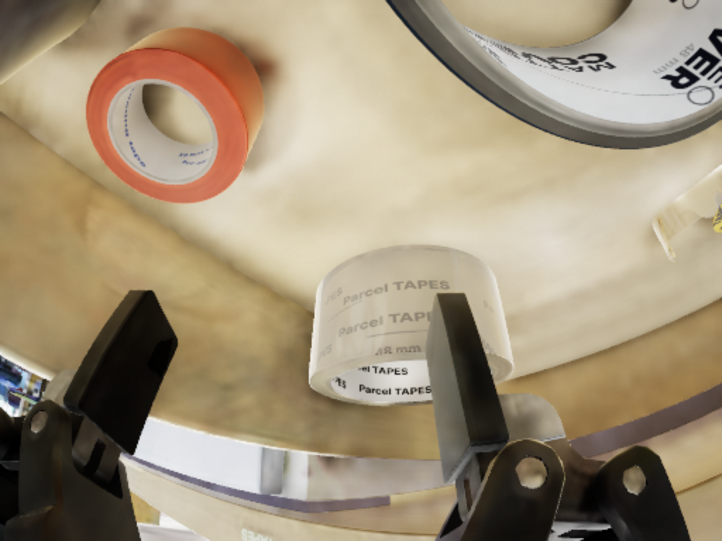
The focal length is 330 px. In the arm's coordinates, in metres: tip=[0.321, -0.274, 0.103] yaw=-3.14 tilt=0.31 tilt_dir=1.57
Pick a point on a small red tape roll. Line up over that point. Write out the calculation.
Small red tape roll: at (233, 83)
Spot straight below the gripper: (312, 180)
Error right in the image: about -0.014 m
Error up in the image: about 0.046 m
Image right, in the arm's axes = (cos(yaw), sin(yaw)) = (cos(-3.14), sin(-3.14)) = (-1.000, -0.002)
Image up, in the arm's axes = (-sin(yaw), cos(yaw)) = (0.002, -1.000)
Move = error right * image right + error up * image up = -0.014 * (-1.000, -0.002) + 0.046 * (0.002, -1.000) = (0.014, -0.046) m
Goal = tip + move = (0.321, -0.274) + (0.014, -0.046) = (0.335, -0.320) m
Distance to move = sqrt(0.014^2 + (-0.046)^2) = 0.048 m
Already lined up (within 0.02 m)? 0.048 >= 0.02, so no
